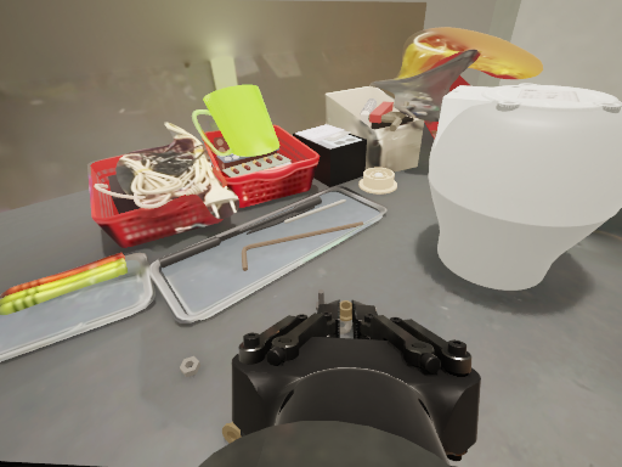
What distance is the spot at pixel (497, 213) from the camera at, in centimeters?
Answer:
approximately 22 centimeters
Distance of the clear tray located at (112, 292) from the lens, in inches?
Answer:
approximately 11 inches
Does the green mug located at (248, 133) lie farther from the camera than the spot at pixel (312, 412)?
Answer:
yes
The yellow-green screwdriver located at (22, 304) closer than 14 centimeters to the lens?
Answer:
no
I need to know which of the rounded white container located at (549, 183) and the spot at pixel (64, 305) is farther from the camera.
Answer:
the spot at pixel (64, 305)
